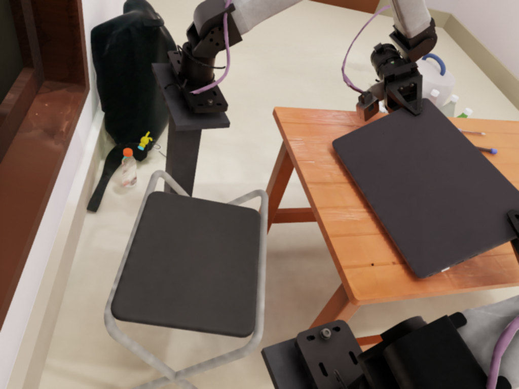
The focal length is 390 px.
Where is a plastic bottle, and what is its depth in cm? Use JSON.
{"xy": [127, 174], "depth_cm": 112.9}
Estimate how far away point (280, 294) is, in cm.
104.0
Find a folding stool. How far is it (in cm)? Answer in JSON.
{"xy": [158, 276], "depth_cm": 60.1}
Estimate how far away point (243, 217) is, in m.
0.723
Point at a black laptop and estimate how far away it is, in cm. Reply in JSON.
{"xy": [465, 213], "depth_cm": 61.1}
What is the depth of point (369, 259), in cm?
60.3
